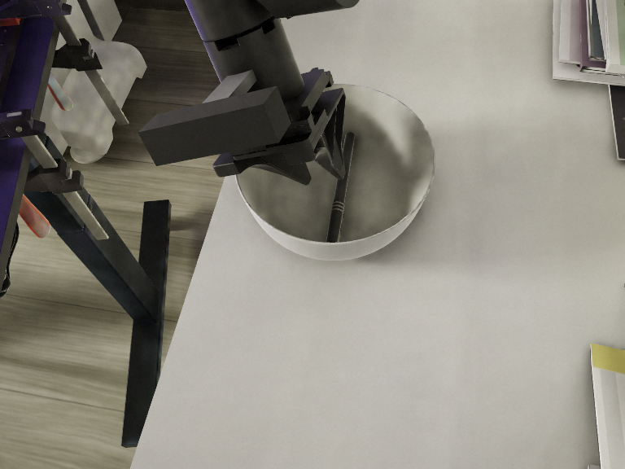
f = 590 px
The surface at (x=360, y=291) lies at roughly 0.506 meters from the camera.
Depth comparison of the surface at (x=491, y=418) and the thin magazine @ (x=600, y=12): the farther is the thin magazine @ (x=600, y=12).
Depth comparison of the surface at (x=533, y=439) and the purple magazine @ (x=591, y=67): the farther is the purple magazine @ (x=591, y=67).
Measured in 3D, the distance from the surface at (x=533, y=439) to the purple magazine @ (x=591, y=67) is 0.368 meters.
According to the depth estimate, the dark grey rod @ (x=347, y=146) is 0.556 meters from the camera.
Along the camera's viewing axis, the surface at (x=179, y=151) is 0.368 meters out.
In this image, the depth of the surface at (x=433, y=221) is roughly 0.537 meters.
